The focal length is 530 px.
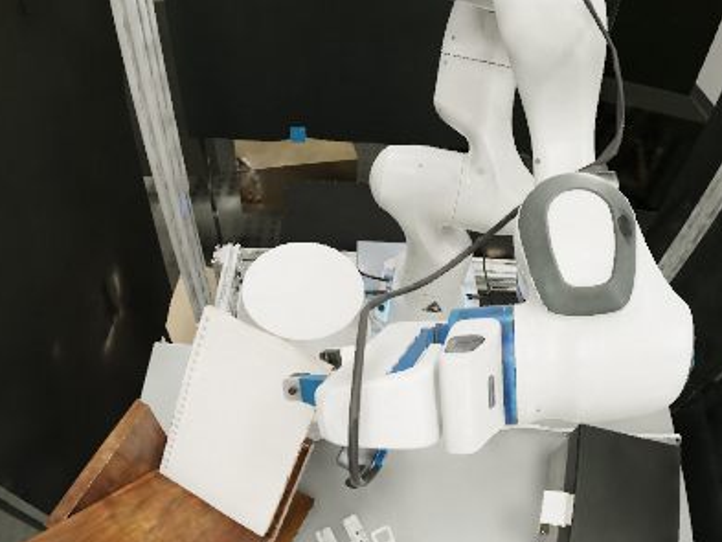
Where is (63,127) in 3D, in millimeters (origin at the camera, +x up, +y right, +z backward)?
(246, -485, -762)

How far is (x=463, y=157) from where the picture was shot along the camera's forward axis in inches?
29.39

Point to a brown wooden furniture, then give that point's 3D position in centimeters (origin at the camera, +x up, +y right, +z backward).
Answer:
[124, 537], at (-22.5, -19.8, -37.8)

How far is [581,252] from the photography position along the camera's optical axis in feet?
1.08

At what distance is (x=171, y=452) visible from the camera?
19.23 inches

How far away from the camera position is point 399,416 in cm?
30.4

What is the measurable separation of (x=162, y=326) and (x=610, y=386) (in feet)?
4.15

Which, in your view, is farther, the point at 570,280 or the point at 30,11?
the point at 30,11

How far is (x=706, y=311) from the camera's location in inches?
40.96

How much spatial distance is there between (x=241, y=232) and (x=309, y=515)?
1.65m

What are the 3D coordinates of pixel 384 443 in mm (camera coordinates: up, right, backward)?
(-103, 15, -308)

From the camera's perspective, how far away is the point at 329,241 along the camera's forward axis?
5.871 ft

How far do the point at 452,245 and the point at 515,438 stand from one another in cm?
31.9

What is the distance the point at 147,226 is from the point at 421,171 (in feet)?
2.55

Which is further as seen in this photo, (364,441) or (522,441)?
(522,441)

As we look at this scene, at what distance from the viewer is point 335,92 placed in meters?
1.45

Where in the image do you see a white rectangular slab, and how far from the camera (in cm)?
(210, 438), 47.2 cm

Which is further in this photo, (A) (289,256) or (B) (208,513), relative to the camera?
(A) (289,256)

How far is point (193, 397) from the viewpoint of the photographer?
0.47 m
